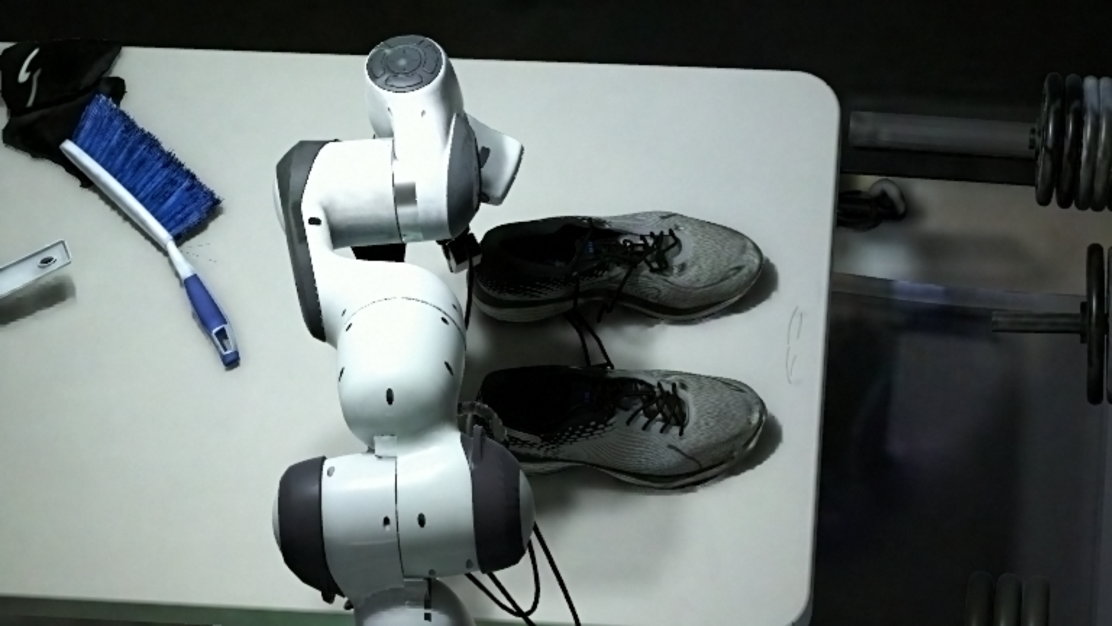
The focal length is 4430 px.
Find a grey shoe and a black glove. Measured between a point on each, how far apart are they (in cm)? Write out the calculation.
Grey shoe: pixel (630, 438), depth ≈ 428.1 cm
Black glove: pixel (28, 78), depth ≈ 453.3 cm
Difference across the image ≈ 71.0 cm
Depth difference = 453.3 − 428.1 = 25.2 cm
Total distance = √(difference across the image² + depth difference²) = √(71.0² + 25.2²) = 75.3 cm
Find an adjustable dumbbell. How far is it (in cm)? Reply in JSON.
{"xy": [1088, 318], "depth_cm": 436.0}
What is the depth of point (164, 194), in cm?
445.5
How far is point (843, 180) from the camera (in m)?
5.41
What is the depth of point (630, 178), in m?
4.47
